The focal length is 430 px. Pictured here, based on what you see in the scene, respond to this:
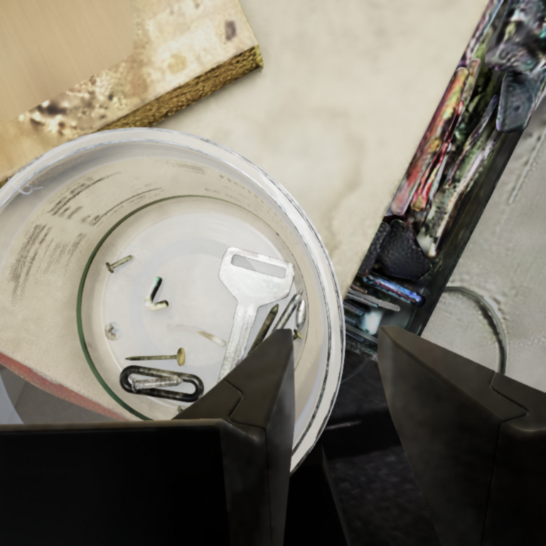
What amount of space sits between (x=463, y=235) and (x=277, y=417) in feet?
1.05

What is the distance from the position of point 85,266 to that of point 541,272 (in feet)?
3.71

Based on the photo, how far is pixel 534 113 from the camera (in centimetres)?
104.1

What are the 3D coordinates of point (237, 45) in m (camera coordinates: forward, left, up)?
(0.166, 0.014, 0.087)

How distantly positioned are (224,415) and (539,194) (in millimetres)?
1196

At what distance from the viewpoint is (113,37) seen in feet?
0.56

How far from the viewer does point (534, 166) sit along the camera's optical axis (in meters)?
1.04

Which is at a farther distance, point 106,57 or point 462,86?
point 462,86

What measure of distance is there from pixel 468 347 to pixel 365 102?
102.0 cm

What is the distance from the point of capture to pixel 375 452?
3.552 ft

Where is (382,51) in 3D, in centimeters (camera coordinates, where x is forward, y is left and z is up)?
(18.0, -4.6, 9.2)

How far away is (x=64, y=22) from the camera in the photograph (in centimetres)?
17.1

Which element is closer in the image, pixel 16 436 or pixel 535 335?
pixel 16 436

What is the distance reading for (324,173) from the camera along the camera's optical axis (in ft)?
0.60

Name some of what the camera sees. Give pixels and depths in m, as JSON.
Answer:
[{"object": "flat metal key", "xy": [266, 291], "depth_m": 0.181}, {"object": "metal fastener", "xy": [151, 382], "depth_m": 0.180}]

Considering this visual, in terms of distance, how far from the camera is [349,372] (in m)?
1.08

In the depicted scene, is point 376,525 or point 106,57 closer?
point 106,57

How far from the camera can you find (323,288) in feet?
0.38
